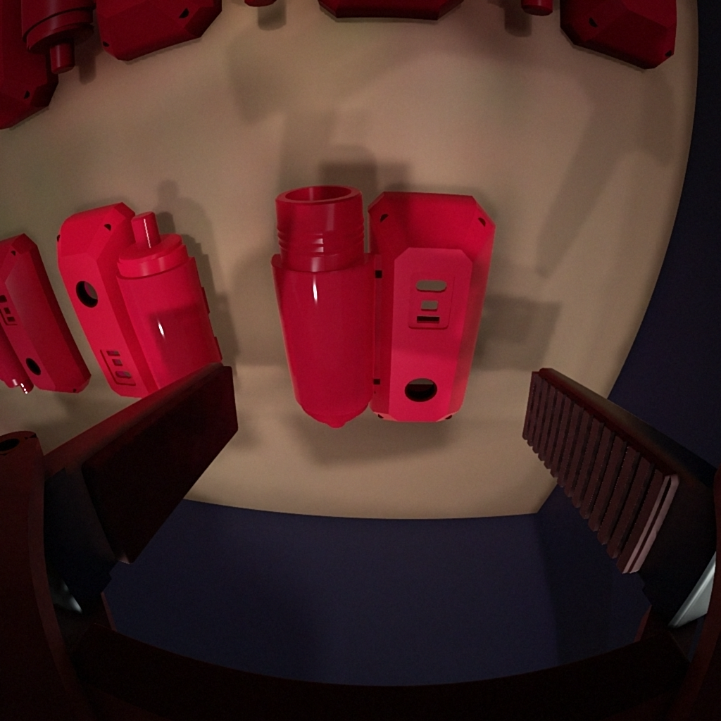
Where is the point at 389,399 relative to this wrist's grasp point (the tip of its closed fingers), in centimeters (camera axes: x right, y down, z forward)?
(0.4, 0.6, 2.5)

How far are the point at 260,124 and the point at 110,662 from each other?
12.2 centimetres

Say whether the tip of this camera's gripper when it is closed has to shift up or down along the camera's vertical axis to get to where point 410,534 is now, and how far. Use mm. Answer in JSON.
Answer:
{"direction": "down", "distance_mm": 108}

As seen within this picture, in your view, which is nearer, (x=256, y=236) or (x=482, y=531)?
(x=256, y=236)

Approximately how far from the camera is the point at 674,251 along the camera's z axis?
10.0 centimetres

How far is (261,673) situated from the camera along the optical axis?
0.483 feet

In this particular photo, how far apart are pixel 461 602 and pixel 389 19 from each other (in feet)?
0.894

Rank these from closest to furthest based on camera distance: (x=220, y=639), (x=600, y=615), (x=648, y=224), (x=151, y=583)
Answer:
(x=648, y=224)
(x=600, y=615)
(x=220, y=639)
(x=151, y=583)

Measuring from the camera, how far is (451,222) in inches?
3.84

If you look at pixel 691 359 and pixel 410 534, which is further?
pixel 410 534

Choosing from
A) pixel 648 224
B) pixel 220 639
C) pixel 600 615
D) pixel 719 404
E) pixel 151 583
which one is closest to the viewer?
pixel 719 404

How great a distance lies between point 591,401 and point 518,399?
9.6 cm

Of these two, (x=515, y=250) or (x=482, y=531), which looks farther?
(x=482, y=531)

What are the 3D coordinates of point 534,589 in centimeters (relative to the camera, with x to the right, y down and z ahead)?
(11.1, 14.6, 18.2)

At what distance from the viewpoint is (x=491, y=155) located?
9.5 cm

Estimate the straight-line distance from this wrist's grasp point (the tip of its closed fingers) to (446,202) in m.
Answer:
0.059

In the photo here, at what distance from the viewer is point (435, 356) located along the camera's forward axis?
0.395 ft

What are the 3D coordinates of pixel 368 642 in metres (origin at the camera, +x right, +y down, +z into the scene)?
(0.005, 0.161, 0.165)

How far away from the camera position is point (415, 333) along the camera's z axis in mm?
115

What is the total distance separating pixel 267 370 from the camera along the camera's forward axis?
15.4 cm

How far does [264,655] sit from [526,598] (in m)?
0.162

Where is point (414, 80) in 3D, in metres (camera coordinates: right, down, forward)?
(0.016, -0.081, 0.083)

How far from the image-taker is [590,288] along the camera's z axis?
0.120 m

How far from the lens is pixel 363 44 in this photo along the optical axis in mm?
76

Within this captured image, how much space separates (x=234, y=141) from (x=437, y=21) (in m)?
0.072

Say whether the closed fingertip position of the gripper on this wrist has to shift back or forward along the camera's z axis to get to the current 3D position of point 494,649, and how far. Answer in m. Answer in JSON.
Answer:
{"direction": "forward", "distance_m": 0.046}

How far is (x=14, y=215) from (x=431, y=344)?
0.195m
